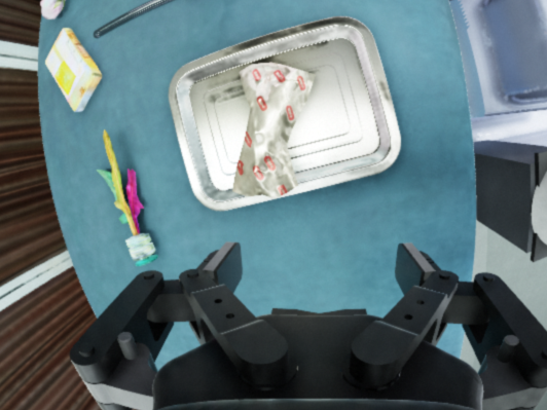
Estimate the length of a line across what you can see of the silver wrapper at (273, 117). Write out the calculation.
Real size ≈ 14.2 cm
Edge pixels: (268, 196), (278, 63)
Size in the image = √((278 − 268)² + (196 − 63)²) = 133 px
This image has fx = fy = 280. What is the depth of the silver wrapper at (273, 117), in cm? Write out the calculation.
Depth = focal length × real size ÷ size in the image = 280 × 14.2 ÷ 133 = 29.9 cm
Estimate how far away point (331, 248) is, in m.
0.33
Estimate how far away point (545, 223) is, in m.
0.28
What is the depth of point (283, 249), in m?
0.34
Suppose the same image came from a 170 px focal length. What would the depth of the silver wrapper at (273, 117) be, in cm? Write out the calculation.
Depth = focal length × real size ÷ size in the image = 170 × 14.2 ÷ 133 = 18.2 cm
